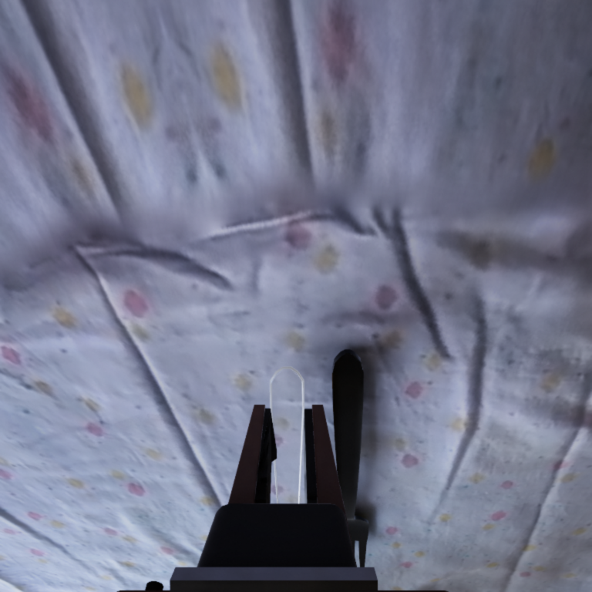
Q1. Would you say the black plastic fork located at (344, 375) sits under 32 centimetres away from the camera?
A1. yes

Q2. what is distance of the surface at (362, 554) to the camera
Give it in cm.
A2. 20.8 centimetres

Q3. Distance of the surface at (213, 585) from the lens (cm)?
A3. 4.3 centimetres

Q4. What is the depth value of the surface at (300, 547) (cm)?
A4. 5.0 centimetres

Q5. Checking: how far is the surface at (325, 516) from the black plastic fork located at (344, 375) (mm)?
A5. 79 millimetres

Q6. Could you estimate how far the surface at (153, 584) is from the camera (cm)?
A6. 7.3 centimetres

